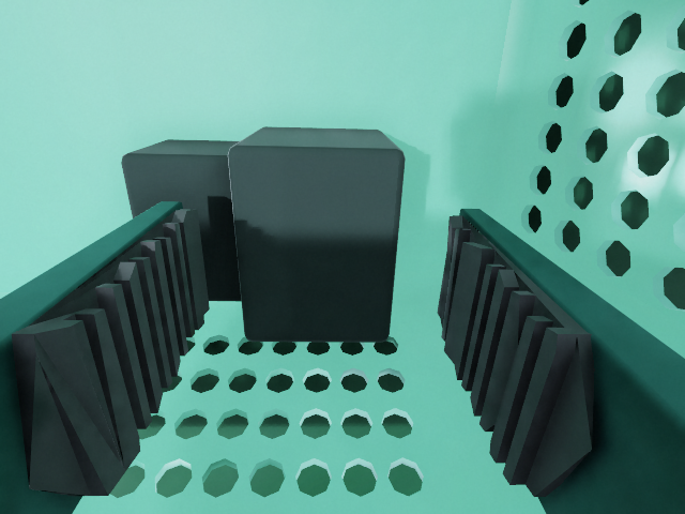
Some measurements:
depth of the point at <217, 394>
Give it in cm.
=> approx. 10.2 centimetres
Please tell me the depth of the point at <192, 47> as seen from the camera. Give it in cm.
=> approx. 10.0 centimetres
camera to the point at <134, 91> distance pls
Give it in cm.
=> approx. 10.4 centimetres
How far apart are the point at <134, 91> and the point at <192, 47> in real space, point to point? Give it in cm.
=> approx. 2.0 centimetres
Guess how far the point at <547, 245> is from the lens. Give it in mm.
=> approx. 97 millimetres
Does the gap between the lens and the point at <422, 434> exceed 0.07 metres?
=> yes
